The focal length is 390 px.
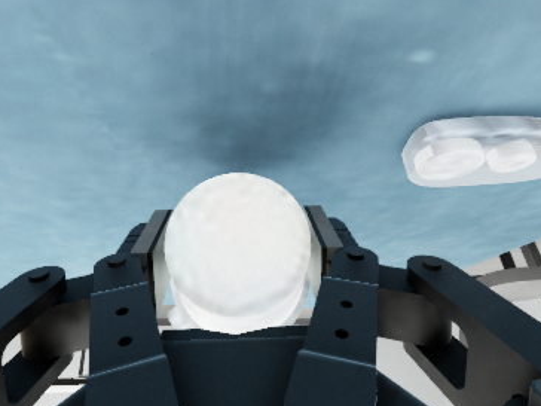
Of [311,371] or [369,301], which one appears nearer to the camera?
[311,371]

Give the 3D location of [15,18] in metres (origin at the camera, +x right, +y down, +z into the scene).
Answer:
(-0.068, -0.049, 0.092)

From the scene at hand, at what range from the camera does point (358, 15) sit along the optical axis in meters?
0.101

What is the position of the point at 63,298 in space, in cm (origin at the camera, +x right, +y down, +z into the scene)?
(-5.3, 2.2, 10.4)

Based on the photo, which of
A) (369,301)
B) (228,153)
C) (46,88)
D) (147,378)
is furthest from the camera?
(228,153)

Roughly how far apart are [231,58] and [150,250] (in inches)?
2.43

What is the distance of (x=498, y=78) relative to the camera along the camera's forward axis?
0.430 feet

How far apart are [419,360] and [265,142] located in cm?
8.8

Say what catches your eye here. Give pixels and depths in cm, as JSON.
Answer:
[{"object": "clear correction tape", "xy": [522, 146], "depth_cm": 14.7}, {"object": "white tapered cylinder", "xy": [214, 269], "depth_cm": 12.8}]

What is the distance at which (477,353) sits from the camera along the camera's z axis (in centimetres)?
9.2

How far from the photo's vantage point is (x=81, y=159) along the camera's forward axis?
0.161 metres

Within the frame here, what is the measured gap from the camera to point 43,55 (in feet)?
0.344

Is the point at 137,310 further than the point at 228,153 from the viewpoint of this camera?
No

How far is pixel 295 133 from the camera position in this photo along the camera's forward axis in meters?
0.153

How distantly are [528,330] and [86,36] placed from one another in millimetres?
124

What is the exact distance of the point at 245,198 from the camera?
5.43 inches

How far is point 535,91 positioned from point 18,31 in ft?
0.551

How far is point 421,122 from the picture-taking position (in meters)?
0.153
